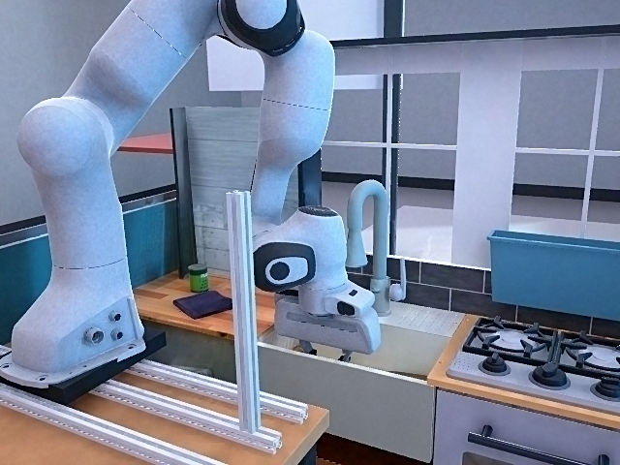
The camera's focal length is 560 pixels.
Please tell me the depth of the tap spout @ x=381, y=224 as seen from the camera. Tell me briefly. 106.2 centimetres from the camera.
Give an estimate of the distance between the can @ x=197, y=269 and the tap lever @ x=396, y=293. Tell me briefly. The distance is about 44.5 centimetres.
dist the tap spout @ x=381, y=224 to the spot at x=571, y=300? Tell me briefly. About 35.9 centimetres, straight-line.
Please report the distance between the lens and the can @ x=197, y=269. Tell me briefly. Its depth is about 122.9 centimetres.
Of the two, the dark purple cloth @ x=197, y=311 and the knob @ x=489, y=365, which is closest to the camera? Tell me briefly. It looks like the knob is nearer.
